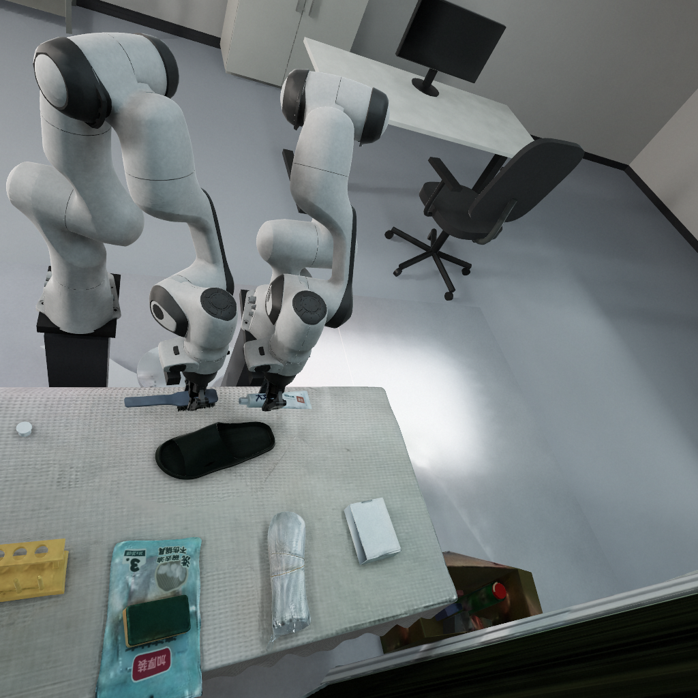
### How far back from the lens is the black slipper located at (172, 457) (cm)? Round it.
~112cm

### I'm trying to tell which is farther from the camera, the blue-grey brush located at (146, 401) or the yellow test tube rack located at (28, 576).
the blue-grey brush

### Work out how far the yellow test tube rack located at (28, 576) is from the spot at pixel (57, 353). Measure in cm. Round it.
~56cm

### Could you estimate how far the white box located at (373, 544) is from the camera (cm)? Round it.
~114cm

